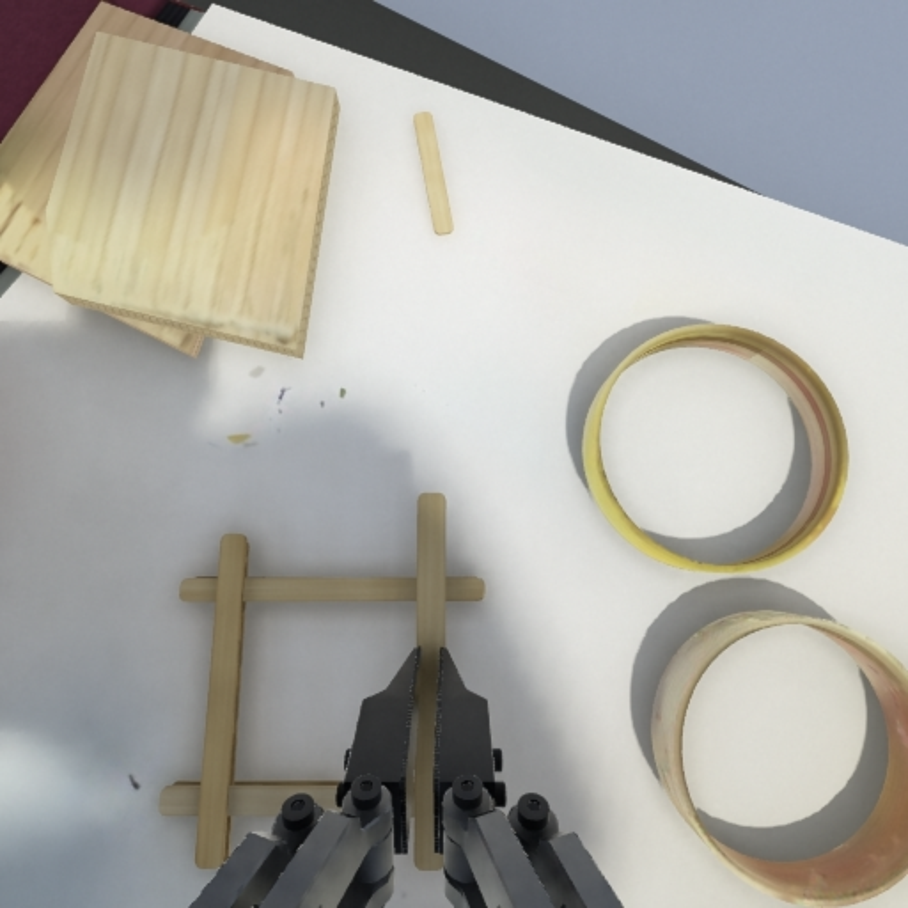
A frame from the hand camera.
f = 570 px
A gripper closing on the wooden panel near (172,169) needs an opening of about 111 mm.
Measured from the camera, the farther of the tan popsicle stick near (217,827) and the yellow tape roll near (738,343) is the yellow tape roll.
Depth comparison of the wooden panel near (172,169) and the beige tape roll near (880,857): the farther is the wooden panel.
